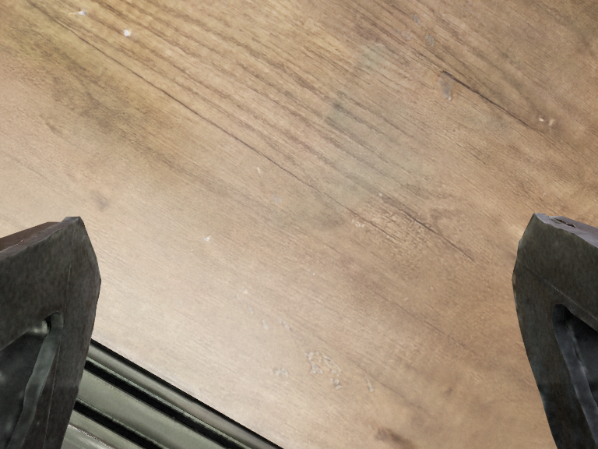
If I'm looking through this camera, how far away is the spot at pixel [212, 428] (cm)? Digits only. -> 36.1
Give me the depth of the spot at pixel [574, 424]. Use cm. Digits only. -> 6.4
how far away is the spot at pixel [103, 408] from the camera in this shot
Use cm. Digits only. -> 34.7
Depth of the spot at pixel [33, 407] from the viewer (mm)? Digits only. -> 62
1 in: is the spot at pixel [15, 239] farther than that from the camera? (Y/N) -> Y
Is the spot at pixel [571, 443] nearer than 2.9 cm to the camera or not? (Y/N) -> N
